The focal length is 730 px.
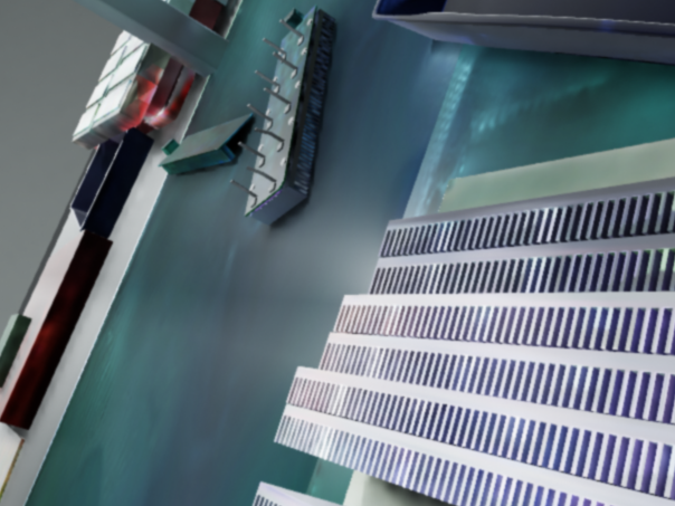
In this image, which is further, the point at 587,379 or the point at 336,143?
the point at 336,143

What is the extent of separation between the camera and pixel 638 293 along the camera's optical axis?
0.167 metres

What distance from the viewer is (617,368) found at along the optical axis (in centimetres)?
16.4

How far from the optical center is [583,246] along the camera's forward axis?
0.613 feet

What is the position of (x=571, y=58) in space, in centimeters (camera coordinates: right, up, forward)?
(9.6, 7.9, 29.9)

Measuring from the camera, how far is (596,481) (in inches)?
6.16

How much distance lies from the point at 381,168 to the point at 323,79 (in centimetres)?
13.6

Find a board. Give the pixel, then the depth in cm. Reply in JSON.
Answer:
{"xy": [282, 169], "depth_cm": 45.2}

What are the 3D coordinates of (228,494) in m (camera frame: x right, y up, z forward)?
(-0.057, -0.126, 0.382)

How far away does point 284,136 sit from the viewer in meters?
0.472

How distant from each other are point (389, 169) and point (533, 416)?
225 millimetres

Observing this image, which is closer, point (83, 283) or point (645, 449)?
point (645, 449)

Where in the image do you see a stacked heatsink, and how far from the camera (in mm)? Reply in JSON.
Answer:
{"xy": [352, 442], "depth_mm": 235}

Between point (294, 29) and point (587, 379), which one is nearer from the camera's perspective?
point (587, 379)

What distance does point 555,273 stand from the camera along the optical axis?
0.193m

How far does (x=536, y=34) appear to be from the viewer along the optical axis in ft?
0.944

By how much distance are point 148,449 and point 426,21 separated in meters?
0.332

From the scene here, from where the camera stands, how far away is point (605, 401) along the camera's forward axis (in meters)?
0.166

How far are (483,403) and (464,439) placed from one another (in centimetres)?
1.1
